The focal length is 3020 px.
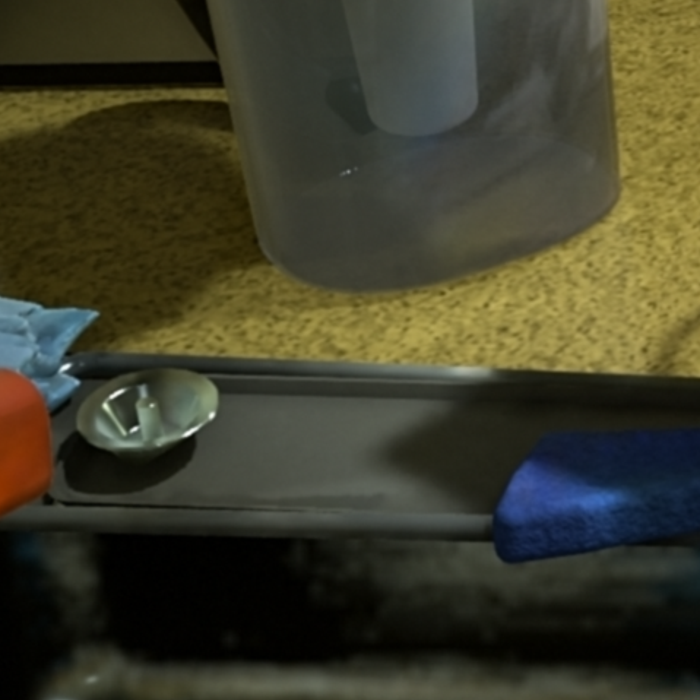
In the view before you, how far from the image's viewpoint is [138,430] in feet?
3.74

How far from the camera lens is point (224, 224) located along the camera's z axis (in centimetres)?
127.8

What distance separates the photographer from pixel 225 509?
1.09 metres

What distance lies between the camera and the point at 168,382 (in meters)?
1.14

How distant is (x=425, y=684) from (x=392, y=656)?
0.02 m

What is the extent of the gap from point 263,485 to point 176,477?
35mm

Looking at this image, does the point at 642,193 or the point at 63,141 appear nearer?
the point at 642,193

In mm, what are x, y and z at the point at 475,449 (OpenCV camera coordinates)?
(46, 36, 1106)

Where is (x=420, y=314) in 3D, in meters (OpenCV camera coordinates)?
(0.028, -0.014, 1.194)

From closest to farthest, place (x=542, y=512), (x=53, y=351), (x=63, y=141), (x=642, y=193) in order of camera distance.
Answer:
(x=542, y=512) → (x=53, y=351) → (x=642, y=193) → (x=63, y=141)

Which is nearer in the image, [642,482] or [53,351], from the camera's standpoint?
[642,482]

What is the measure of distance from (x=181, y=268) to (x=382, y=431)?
16.4cm

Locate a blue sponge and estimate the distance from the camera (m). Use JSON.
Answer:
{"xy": [558, 518], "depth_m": 1.013}

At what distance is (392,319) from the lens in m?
1.19

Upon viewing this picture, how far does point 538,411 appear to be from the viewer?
112.2cm

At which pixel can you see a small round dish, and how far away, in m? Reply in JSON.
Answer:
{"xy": [155, 404], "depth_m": 1.123}

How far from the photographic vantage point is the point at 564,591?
1.18m

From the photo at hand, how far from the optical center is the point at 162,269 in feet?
4.11

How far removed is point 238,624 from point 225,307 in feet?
0.43
